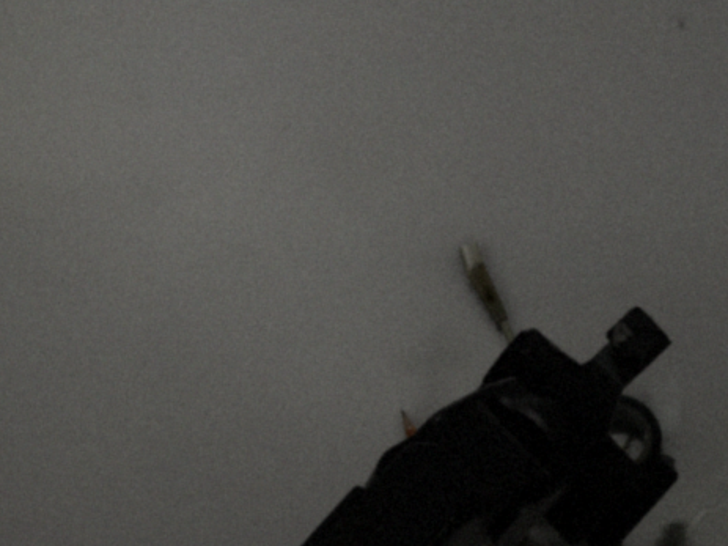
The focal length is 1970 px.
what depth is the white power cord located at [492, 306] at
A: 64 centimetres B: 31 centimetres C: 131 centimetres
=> C: 131 centimetres
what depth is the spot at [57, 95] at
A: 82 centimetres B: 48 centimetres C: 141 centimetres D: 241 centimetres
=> C: 141 centimetres
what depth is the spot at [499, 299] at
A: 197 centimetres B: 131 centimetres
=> B: 131 centimetres
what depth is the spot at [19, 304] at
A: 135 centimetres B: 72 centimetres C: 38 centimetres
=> A: 135 centimetres
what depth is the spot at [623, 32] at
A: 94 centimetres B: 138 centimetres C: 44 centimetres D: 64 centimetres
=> B: 138 centimetres
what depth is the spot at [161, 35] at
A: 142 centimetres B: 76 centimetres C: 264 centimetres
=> A: 142 centimetres
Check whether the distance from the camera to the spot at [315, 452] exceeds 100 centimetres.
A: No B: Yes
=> B: Yes
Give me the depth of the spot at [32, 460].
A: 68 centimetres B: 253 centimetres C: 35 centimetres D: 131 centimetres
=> D: 131 centimetres
